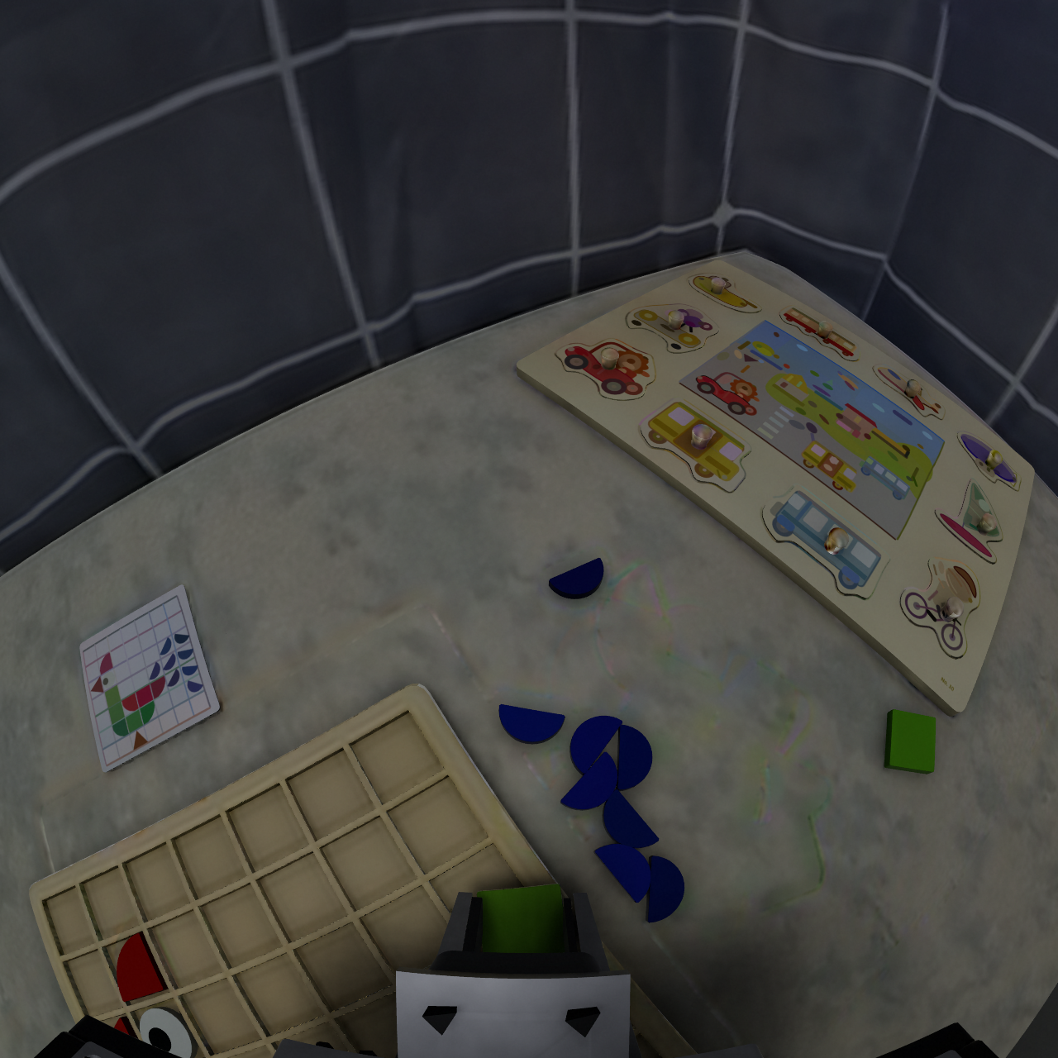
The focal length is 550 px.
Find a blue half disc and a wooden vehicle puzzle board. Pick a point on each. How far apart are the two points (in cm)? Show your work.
Blue half disc: at (571, 581), depth ≈ 22.5 cm
Wooden vehicle puzzle board: at (766, 402), depth ≈ 28.6 cm
Gap in the image plane ≈ 15.0 cm
Depth gap = 28.6 - 22.5 = 6.1 cm
Straight-line distance = sqrt(gap in the image plane^2 + depth gap^2) = sqrt(15.0^2 + 6.1^2) = 16.2 cm
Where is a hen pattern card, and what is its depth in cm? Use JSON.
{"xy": [160, 664], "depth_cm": 20.3}
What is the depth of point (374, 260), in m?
0.269
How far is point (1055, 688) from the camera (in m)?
0.186
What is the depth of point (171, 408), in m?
0.258
